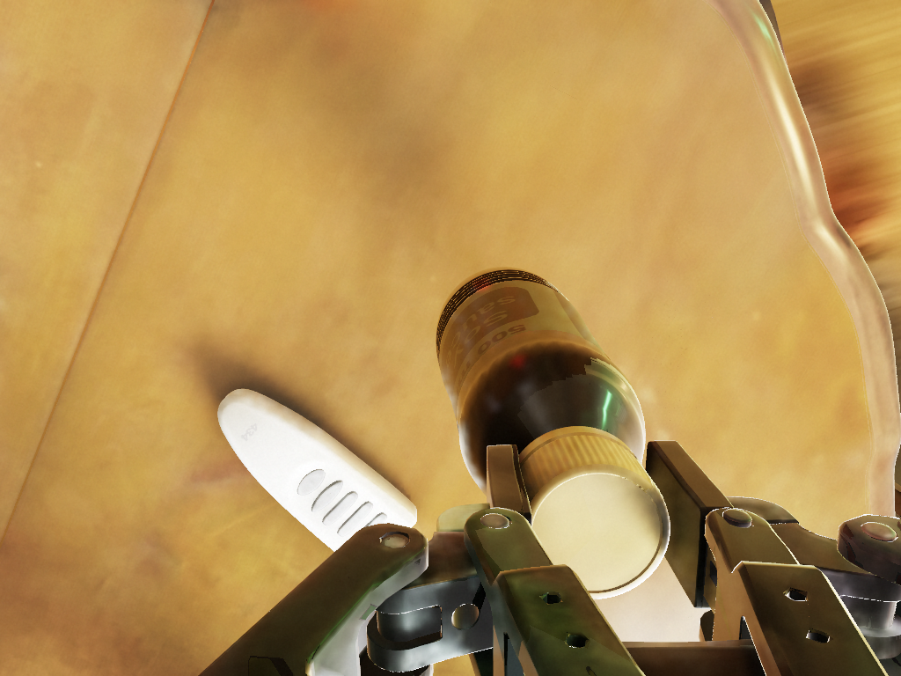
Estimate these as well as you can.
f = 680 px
State the lateral offset of the white remote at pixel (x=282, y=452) with respect to the gripper tips. Answer: Around 12.2 cm left.
If we only count the gripper's forward direction, how far is the white remote from the fingertips? Answer: 20.1 cm in the pointing direction.
